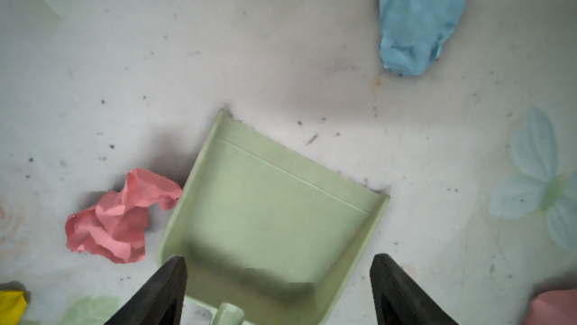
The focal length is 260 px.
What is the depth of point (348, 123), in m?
0.179
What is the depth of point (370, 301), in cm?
19.9
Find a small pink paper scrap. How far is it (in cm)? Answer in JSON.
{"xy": [96, 235], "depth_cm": 16.0}
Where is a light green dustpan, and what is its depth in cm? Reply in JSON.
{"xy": [297, 227], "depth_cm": 18.5}
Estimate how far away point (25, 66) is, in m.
0.161
